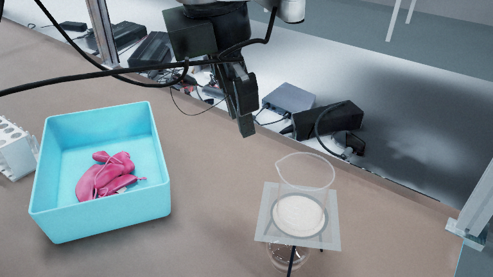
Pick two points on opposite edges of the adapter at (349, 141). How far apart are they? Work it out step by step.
Physical span ~ 9.6 cm
Endpoints: (332, 134), (365, 148)
Apparent span = sqrt((365 - 332)**2 + (148 - 134)**2) = 36 px
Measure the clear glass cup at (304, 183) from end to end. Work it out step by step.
Physical span ~ 12.2 cm
Endpoints: (304, 152), (305, 232)
Apparent span = sqrt((305 - 304)**2 + (232 - 152)**2) = 80 px
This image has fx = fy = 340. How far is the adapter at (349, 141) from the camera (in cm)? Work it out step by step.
Depth = focal length * physical span / apparent span = 340 * 9.6 / 36 = 90.7 cm
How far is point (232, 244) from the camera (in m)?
0.648
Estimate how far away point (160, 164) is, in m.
0.773
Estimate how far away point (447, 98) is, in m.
1.143
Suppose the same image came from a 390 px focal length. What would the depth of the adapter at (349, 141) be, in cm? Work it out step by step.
Depth = focal length * physical span / apparent span = 390 * 9.6 / 36 = 104.0 cm
